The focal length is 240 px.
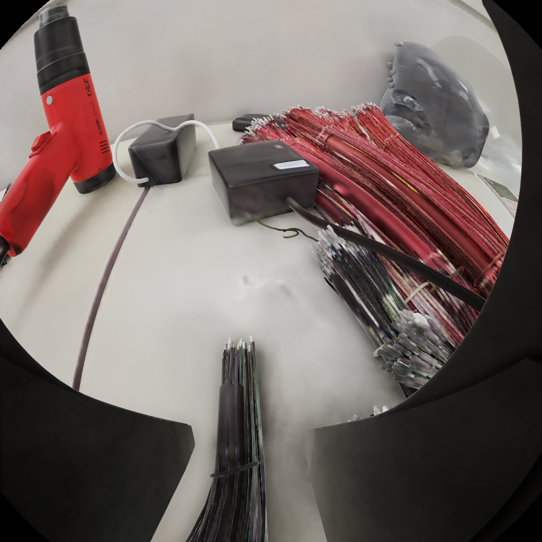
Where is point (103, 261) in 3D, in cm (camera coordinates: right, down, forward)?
(-12.9, -0.8, 15.5)

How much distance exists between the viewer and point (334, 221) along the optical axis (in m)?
0.17

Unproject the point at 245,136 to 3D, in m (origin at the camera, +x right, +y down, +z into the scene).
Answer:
(-0.030, -0.158, 0.253)

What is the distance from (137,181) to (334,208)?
17.9 cm

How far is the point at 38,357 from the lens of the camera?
0.329 feet

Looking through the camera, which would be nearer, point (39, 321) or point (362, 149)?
point (39, 321)

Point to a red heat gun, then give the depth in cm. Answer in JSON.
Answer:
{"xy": [70, 122], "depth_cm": 15.7}

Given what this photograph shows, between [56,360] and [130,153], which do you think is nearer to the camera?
[56,360]

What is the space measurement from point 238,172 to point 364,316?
0.13 meters

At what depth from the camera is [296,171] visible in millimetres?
167

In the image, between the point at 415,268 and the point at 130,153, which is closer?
the point at 415,268

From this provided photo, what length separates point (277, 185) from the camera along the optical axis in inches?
6.53

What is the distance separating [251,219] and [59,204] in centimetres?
27.0

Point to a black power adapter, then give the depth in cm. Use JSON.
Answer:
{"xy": [258, 176], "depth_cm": 16.1}

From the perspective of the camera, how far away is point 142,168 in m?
0.21

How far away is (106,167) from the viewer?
0.23 metres

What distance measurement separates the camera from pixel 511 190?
28.5 cm

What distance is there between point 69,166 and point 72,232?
7.4 cm

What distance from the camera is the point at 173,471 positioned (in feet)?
0.18
